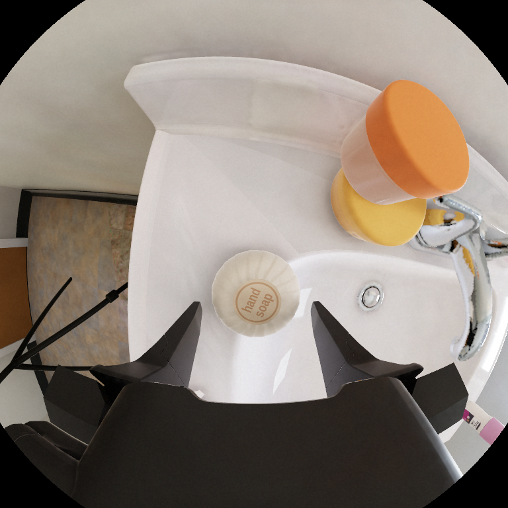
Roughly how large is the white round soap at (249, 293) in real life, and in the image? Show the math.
Physical span ≈ 5.6 cm
Edges: (211, 293), (300, 293)
Span in pixels = 300 - 211 = 89 px
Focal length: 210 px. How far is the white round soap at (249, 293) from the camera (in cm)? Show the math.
Depth = focal length · physical span / span in pixels = 210 · 5.6 / 89 = 13.2 cm
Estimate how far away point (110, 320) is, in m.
1.037
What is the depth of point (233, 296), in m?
0.125
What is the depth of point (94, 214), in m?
0.995
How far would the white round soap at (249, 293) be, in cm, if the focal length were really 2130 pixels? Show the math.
Depth = focal length · physical span / span in pixels = 2130 · 5.6 / 89 = 134.0 cm
